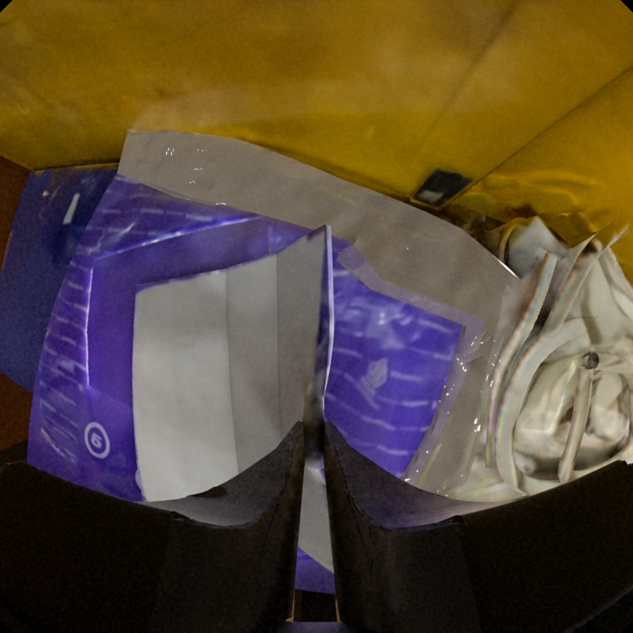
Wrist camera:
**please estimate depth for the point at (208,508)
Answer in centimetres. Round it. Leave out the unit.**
4

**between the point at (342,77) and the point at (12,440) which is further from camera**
point at (12,440)

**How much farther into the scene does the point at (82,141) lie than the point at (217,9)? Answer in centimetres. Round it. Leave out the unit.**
15

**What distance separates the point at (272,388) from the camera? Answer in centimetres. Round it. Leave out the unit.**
18

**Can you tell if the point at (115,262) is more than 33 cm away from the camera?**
No.

